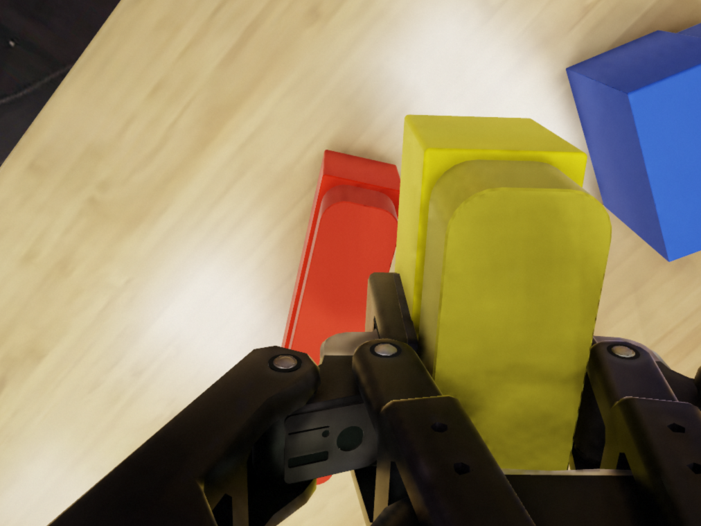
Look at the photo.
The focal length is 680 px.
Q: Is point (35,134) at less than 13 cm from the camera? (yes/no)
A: No
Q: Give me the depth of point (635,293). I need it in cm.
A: ~31.2 cm
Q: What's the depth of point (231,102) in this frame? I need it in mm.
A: ~275 mm
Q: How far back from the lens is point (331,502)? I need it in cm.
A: ~35.8 cm
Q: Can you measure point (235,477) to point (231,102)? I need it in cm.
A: ~20.3 cm
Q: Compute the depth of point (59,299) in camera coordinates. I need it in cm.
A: ~30.8 cm
